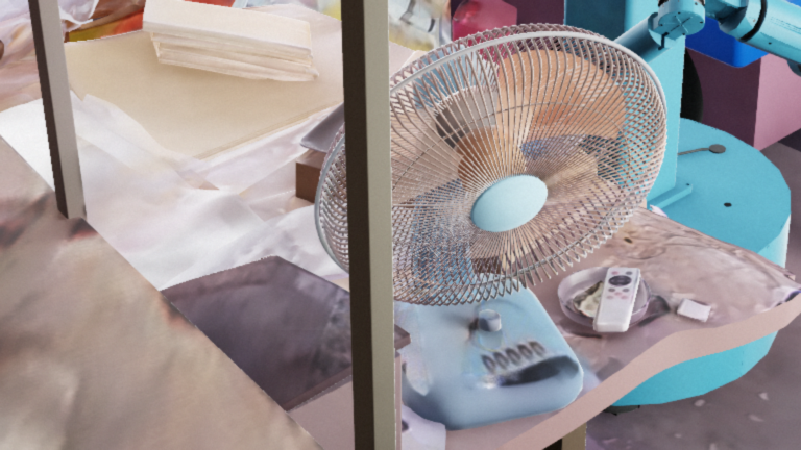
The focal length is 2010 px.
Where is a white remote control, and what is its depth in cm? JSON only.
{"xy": [609, 308], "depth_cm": 258.2}
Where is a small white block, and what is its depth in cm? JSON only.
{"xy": [687, 309], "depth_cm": 261.3}
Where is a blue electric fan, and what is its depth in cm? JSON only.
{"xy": [472, 356], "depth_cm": 245.2}
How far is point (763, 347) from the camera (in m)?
3.22
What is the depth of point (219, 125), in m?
2.98
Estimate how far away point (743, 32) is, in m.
2.47
